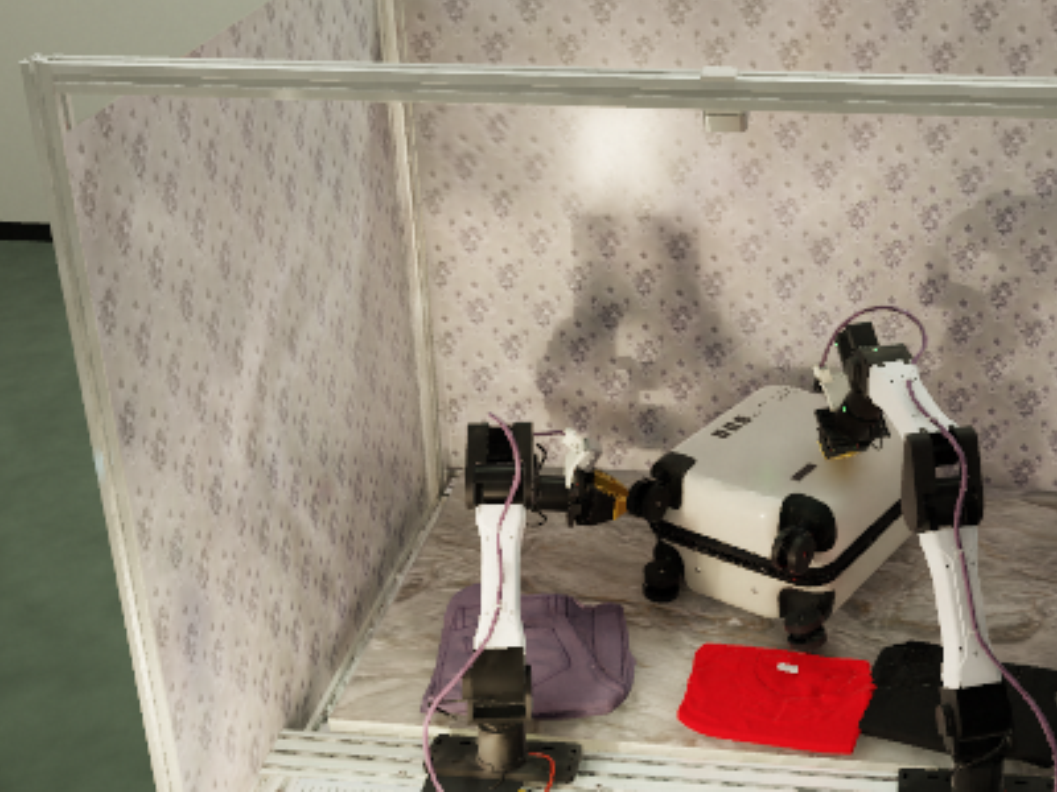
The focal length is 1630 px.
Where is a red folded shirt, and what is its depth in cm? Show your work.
Pixel: (801, 700)
Opposite edges: (687, 687), (866, 709)
Size in the image = √((866 − 687)² + (709 − 687)²) = 180 px
Physical size ≈ 24.8 cm
Distance = focal length × physical size ÷ size in the image = 1630 × 24.8 ÷ 180 = 224.6 cm
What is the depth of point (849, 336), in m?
2.324
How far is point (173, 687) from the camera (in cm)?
185.7
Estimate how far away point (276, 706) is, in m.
2.176
